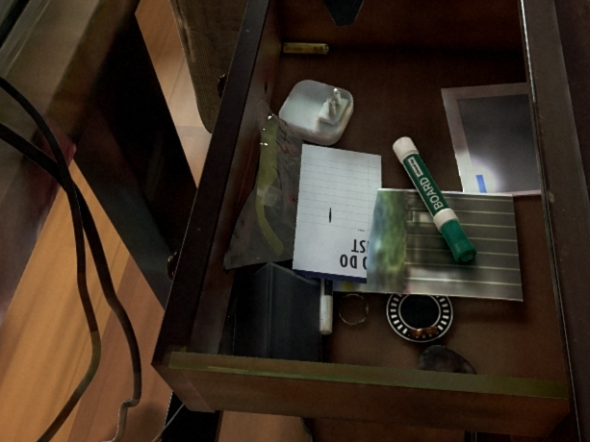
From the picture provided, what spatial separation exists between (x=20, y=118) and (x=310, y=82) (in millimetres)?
275

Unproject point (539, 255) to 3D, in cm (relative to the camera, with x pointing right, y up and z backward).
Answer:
(19.2, -2.7, -47.5)

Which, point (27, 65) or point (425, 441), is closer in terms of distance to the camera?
point (27, 65)

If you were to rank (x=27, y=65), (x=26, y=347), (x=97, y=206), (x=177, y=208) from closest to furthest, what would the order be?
(x=27, y=65)
(x=177, y=208)
(x=26, y=347)
(x=97, y=206)

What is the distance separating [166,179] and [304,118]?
162mm

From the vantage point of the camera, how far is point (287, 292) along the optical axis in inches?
17.50

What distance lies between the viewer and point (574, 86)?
1.396ft

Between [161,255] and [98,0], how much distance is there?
30.2 cm

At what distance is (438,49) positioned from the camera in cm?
60.6

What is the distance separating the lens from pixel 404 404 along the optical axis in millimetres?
391

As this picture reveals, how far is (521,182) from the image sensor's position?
51.0 centimetres

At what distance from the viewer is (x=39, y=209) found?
14.88 inches

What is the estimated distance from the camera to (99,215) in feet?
4.05

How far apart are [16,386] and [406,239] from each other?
828 millimetres

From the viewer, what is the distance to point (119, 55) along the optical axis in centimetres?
49.6

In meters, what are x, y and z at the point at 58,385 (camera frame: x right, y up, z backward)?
(-0.385, -0.269, -1.052)

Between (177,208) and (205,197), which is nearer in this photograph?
(205,197)
